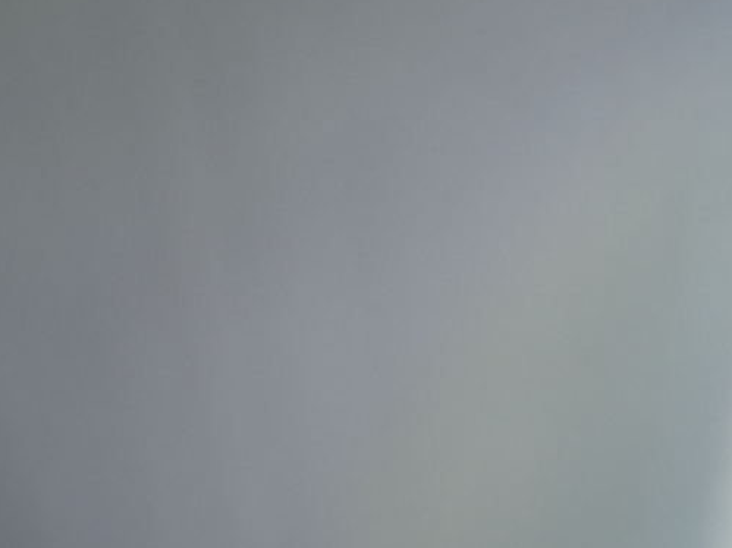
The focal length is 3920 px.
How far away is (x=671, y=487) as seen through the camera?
488 millimetres

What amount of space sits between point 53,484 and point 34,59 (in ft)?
0.222

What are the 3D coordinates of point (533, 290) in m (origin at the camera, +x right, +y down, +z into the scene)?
(0.019, 0.002, 0.440)

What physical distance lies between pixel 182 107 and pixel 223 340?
37mm

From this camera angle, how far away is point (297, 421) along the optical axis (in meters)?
0.440

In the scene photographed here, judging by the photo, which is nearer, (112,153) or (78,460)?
(112,153)

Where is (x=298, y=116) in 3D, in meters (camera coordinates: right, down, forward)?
(-0.007, -0.016, 0.405)

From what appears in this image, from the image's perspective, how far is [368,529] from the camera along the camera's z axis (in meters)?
0.458

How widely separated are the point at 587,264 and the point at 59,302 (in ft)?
0.206

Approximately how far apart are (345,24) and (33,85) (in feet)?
0.106

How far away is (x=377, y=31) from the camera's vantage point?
1.311 feet

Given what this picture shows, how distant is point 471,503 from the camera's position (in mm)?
462

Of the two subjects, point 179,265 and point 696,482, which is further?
point 696,482

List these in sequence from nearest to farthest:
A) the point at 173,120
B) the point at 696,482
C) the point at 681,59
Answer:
1. the point at 173,120
2. the point at 681,59
3. the point at 696,482

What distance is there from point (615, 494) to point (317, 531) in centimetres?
4.3

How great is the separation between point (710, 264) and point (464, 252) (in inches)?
1.72

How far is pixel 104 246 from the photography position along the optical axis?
41.3 centimetres

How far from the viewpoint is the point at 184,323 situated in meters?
0.423

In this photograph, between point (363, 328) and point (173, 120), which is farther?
point (363, 328)

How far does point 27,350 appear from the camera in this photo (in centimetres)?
42.4

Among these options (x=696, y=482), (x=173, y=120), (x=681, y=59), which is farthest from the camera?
(x=696, y=482)

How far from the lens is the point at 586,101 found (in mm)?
423

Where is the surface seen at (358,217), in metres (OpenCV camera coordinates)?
(-0.001, -0.006, 0.419)
